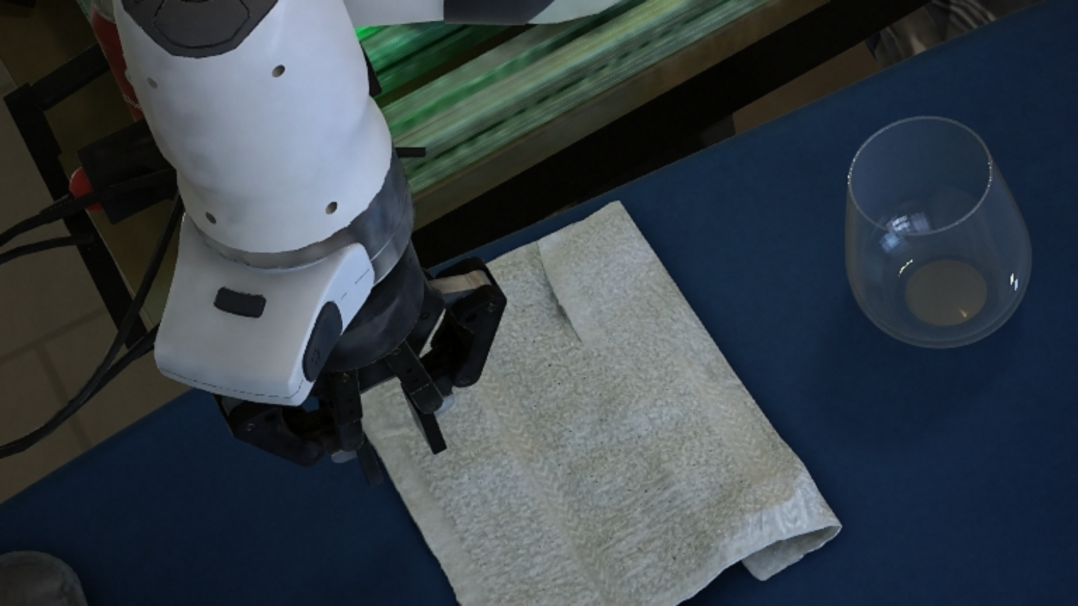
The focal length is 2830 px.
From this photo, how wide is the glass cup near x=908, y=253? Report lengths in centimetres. In reality, the glass cup near x=908, y=253 is 9 cm wide.
